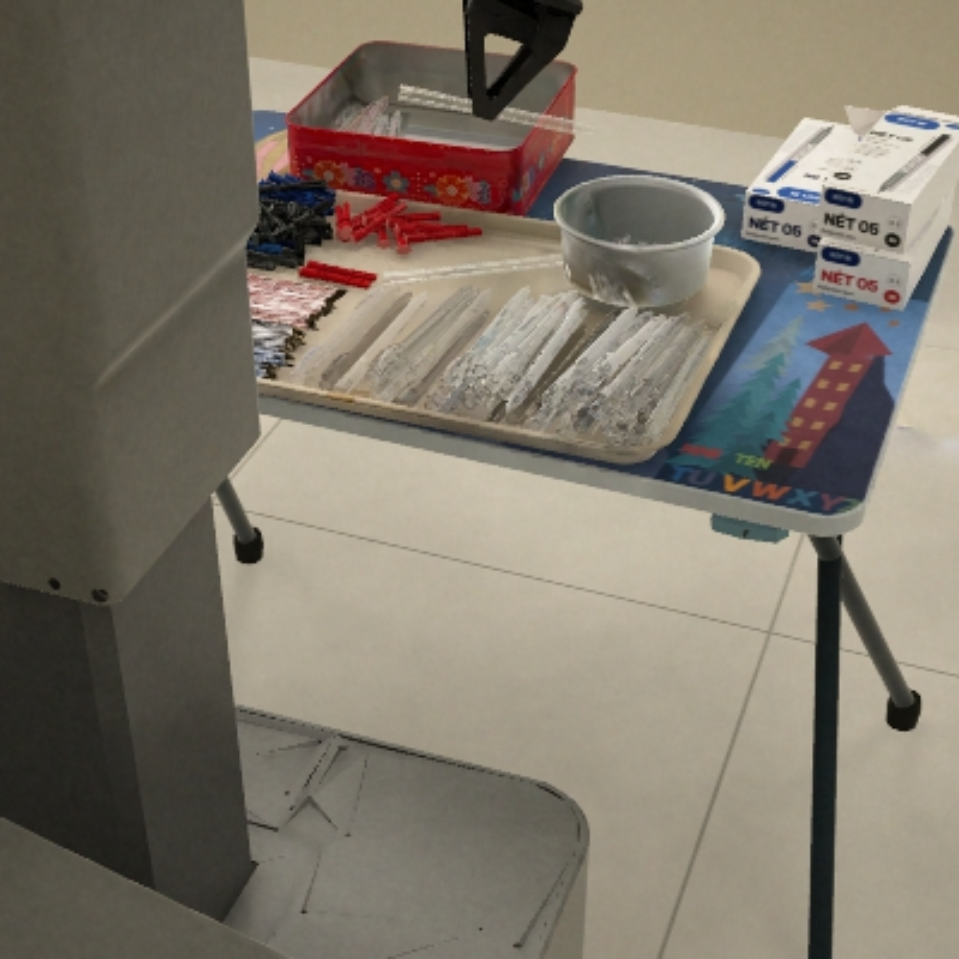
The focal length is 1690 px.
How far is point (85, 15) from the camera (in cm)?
62.0
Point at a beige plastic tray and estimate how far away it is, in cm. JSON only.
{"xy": [737, 267], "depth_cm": 119.8}
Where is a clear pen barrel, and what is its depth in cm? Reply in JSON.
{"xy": [626, 408], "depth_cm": 100.9}
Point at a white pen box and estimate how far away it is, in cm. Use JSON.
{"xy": [912, 169], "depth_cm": 117.7}
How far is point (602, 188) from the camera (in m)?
1.182
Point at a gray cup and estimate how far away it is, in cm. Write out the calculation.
Location: (672, 272)
Edges: (564, 246), (712, 246)
Size in the image = 712 - 564 = 148 px
Actual size ≈ 9.8 cm
Depth = focal length * actual size / size in the image = 1690 * 9.8 / 148 = 111.9 cm
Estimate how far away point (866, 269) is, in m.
1.159
